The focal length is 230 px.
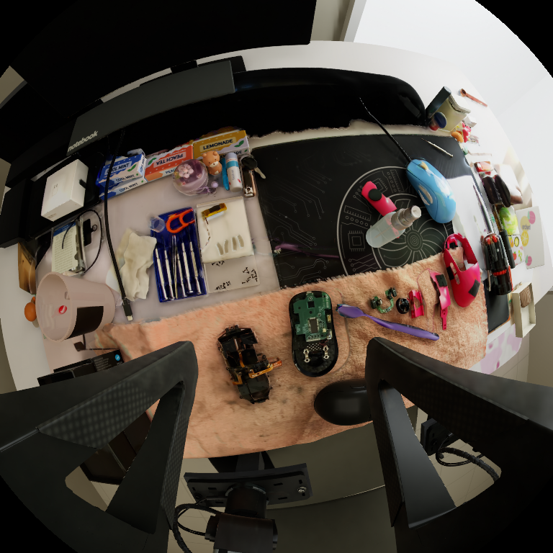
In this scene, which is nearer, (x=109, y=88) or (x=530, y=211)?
(x=109, y=88)

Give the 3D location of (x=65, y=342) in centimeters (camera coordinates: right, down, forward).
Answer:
(-37.7, 11.8, 28.6)

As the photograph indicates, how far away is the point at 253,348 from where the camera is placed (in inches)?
10.96

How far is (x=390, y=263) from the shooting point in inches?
12.05

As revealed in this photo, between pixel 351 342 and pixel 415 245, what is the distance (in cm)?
17.4

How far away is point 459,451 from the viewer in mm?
199

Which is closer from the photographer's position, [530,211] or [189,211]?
[189,211]

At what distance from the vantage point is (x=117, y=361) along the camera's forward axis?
26.8 centimetres

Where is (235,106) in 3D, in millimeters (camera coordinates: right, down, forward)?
(-64, -262, 291)

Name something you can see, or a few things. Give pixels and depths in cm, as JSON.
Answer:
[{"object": "black mouse", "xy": [335, 408], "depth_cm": 25.1}, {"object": "translucent spray bottle", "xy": [381, 231], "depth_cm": 25.5}, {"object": "pale pink container", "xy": [88, 311], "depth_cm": 22.6}, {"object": "white box", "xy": [67, 181], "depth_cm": 24.3}]

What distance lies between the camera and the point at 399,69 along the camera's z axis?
0.353 metres

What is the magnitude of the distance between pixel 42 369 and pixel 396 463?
1.910 ft

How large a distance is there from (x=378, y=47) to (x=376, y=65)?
11.5cm

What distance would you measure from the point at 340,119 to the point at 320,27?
639mm

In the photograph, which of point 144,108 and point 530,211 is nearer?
point 144,108

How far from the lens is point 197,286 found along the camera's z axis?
29.0 cm

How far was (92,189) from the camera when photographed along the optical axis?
27.6 centimetres

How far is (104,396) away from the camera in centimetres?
2.9
